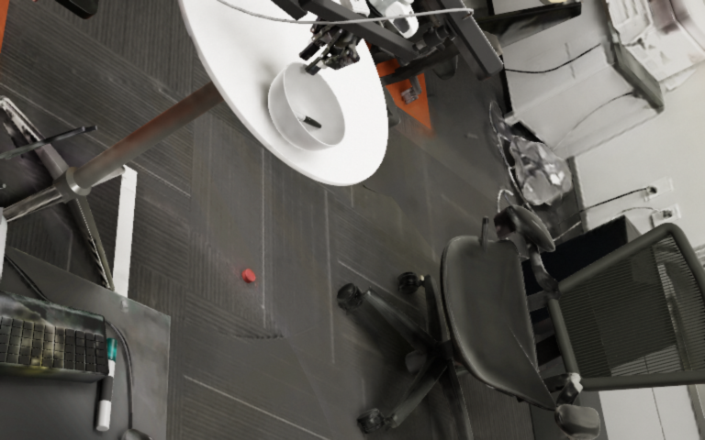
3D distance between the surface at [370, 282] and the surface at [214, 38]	163cm
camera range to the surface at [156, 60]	312cm
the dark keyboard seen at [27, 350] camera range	133cm
